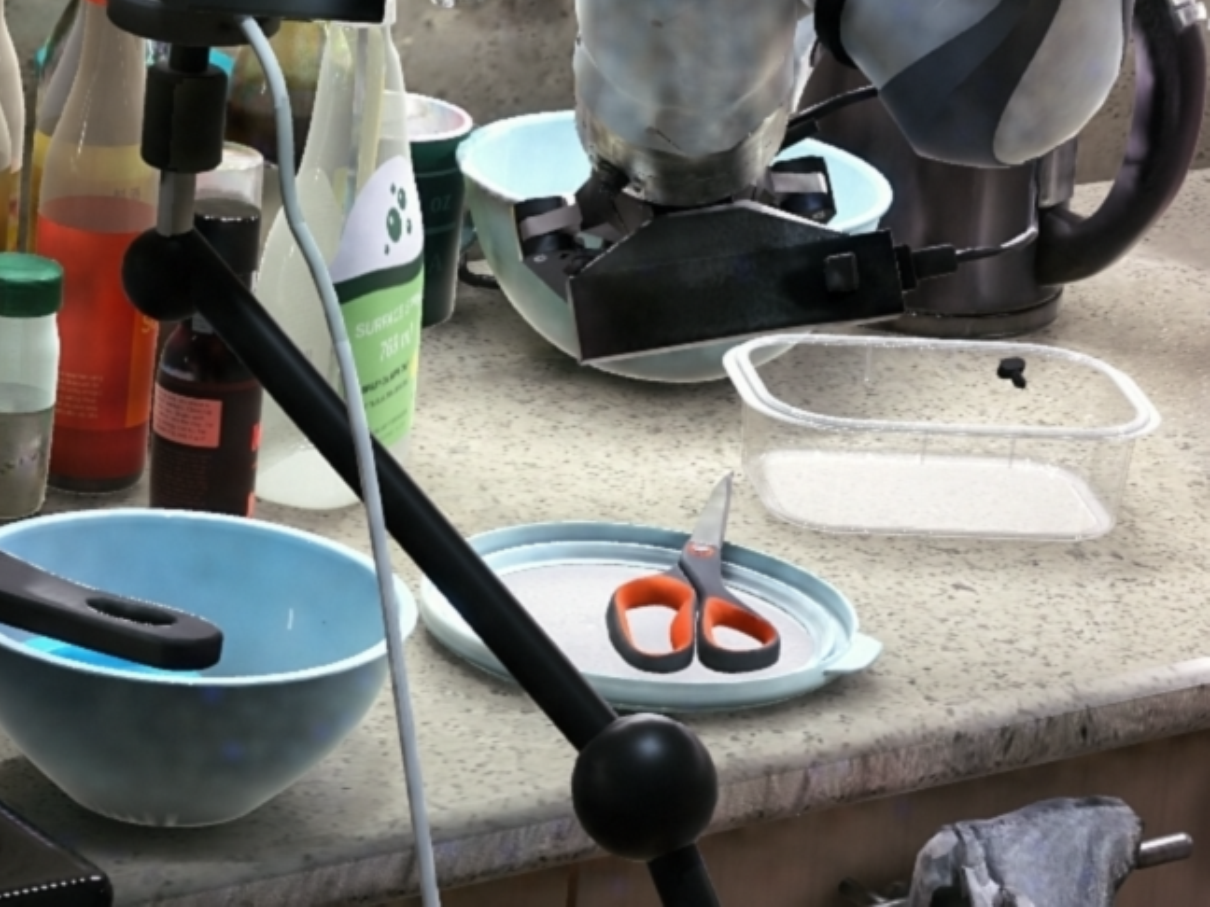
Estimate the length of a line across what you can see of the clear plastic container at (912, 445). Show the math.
Actual size ≈ 18.2 cm
Edge pixels: (741, 430), (1135, 445)
Apparent size = √((1135 - 741)² + (445 - 430)²) = 394 px
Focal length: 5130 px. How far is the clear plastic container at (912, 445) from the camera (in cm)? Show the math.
Distance = focal length × actual size / apparent size = 5130 × 18.2 / 394 = 237.0 cm
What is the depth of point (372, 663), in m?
1.944
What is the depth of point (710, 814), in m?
1.505
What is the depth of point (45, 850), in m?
1.805
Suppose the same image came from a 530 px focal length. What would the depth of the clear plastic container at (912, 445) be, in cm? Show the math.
Distance = focal length × actual size / apparent size = 530 × 18.2 / 394 = 24.5 cm
